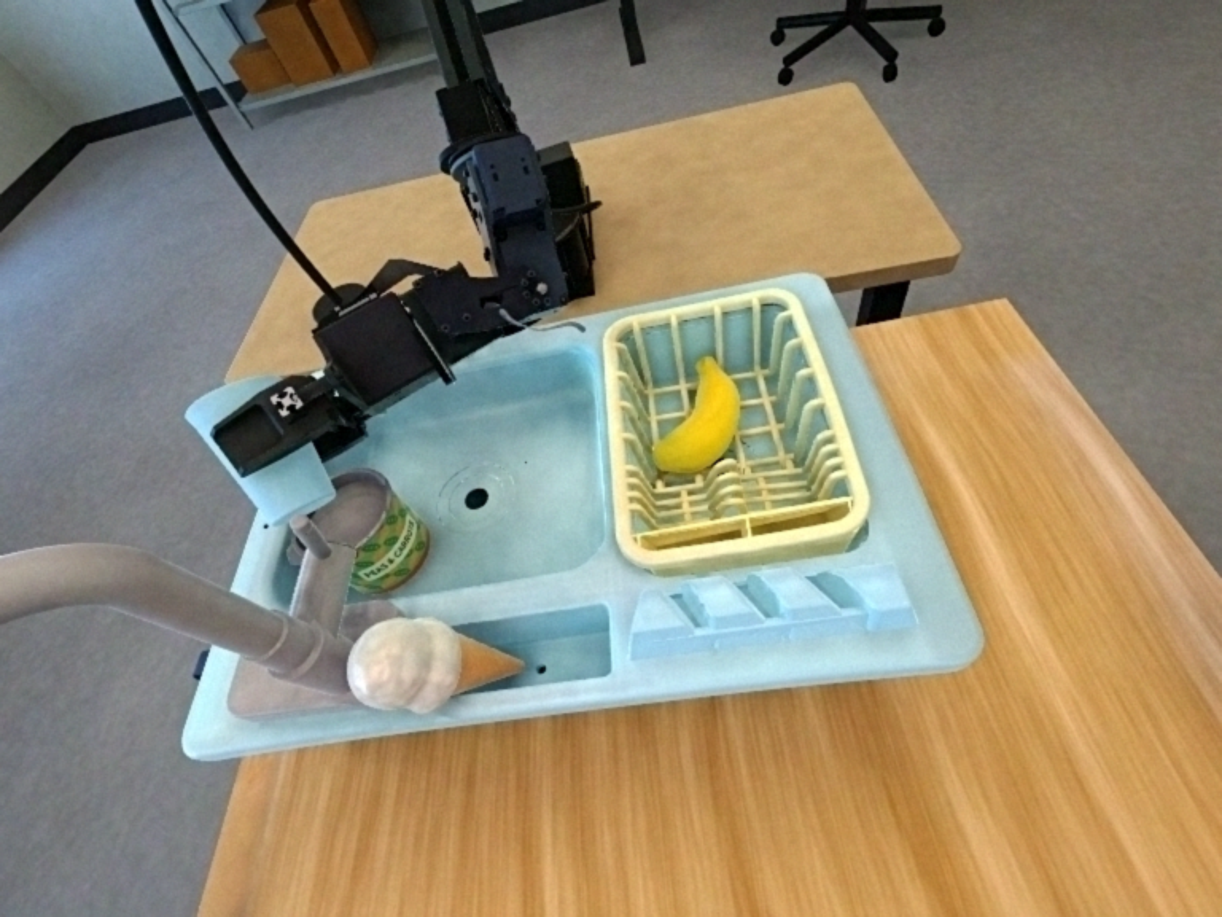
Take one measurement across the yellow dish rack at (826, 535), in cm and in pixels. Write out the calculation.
Actual size: about 13.0 cm
Edges: (609, 448), (843, 416)
Size in the image = sqrt((843 - 609)^2 + (448 - 416)^2) = 236 px
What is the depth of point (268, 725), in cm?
27.8
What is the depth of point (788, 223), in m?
0.59
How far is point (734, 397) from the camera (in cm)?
36.3
